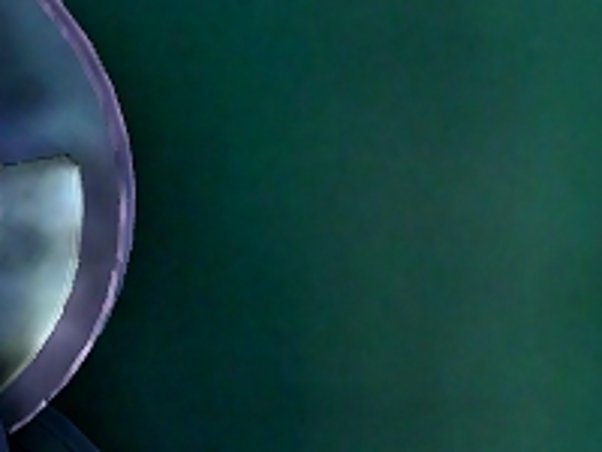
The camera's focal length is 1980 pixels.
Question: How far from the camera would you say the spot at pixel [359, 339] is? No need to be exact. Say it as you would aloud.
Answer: Thirteen centimetres.

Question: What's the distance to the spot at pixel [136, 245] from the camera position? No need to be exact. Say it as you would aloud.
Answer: Thirteen centimetres.

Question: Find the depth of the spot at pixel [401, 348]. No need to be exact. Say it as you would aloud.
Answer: Thirteen centimetres.

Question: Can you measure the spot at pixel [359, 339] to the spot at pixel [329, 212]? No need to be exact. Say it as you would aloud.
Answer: One centimetre.

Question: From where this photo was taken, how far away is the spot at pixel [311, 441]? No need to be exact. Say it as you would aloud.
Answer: Fourteen centimetres.

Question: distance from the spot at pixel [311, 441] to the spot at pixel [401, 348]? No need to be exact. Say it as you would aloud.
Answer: One centimetre.

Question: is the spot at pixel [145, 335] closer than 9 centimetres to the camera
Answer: No.

